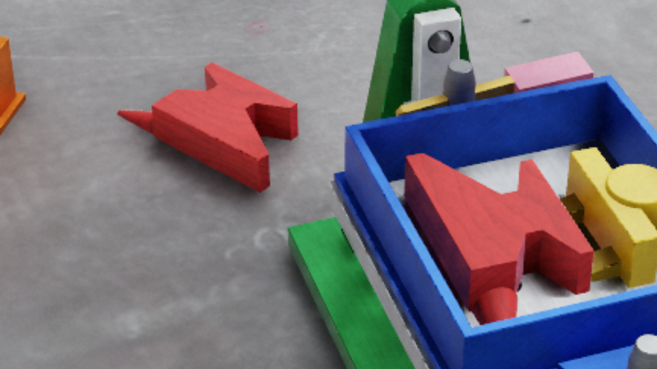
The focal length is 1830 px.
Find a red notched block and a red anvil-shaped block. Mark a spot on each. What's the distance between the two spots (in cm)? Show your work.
Red notched block: at (232, 149), depth ≈ 78.7 cm
Red anvil-shaped block: at (498, 248), depth ≈ 59.6 cm
Difference across the image ≈ 10.6 cm
Depth difference = 78.7 - 59.6 = 19.1 cm
Straight-line distance = √(difference across the image² + depth difference²) = √(10.6² + 19.1²) = 21.8 cm
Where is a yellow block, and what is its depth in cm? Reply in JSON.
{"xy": [618, 198], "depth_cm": 61.3}
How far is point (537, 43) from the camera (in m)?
0.886
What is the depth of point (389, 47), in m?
0.695
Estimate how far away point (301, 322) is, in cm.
72.2
